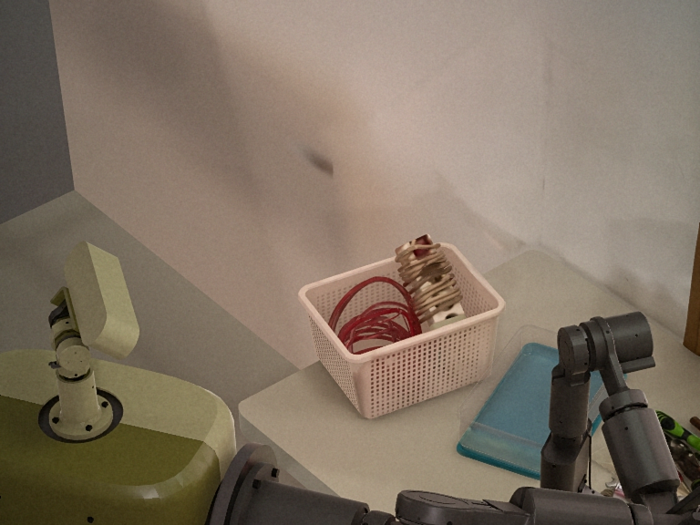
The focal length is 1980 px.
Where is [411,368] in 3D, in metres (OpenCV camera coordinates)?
(0.089, 0.154, 2.878)

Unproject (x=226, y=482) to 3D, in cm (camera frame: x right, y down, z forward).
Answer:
(-12.9, 23.0, 207.3)

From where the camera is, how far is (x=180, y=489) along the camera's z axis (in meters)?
2.047

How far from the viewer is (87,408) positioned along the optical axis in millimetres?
2105

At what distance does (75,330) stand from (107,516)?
0.663ft

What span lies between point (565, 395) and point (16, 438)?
0.659 m

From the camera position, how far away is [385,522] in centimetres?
207.3

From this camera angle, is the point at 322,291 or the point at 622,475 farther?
the point at 322,291

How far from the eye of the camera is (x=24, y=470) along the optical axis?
207.1cm

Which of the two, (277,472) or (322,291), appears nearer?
(277,472)

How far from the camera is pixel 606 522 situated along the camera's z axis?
2.108m

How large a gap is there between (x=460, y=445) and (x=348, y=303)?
302 millimetres

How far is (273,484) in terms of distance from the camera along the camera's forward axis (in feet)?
6.957

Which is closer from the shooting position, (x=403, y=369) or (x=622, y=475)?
(x=622, y=475)

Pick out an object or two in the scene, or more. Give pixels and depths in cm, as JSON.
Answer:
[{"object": "power strip", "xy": [418, 256], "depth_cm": 297.1}, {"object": "blue plastic container", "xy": [488, 460], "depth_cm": 281.6}, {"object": "red cable coil", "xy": [411, 317], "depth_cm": 298.3}]

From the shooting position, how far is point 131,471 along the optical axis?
2.058 meters

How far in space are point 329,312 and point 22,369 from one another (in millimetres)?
868

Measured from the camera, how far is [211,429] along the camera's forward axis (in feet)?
6.904
